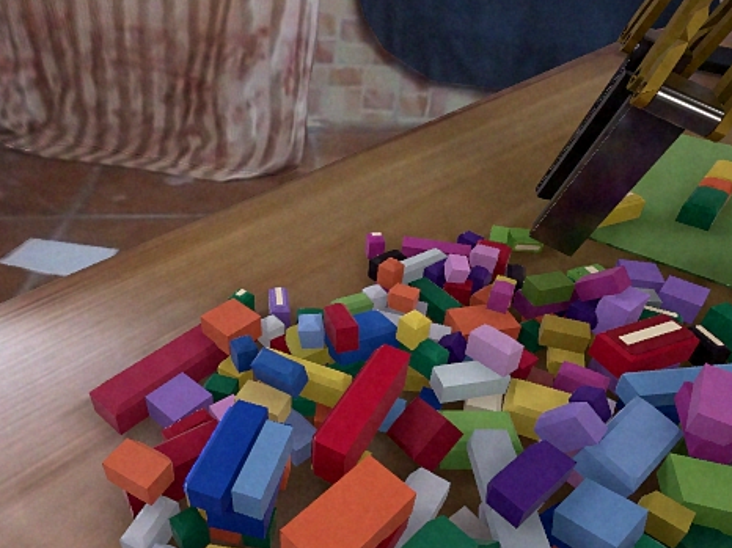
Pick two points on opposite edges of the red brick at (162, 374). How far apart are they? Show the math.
Real span ≈ 4.7 cm
Opposite edges: (100, 416), (213, 341)
Span in pixels = √((213 - 100)² + (416 - 341)²) = 136 px
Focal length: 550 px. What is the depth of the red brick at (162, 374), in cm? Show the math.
Distance = focal length · real span / span in pixels = 550 · 4.7 / 136 = 19.0 cm
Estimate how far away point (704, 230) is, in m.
0.292
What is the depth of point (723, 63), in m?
0.522
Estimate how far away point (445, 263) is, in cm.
24.7
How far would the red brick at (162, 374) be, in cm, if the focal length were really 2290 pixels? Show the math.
Distance = focal length · real span / span in pixels = 2290 · 4.7 / 136 = 79.1 cm
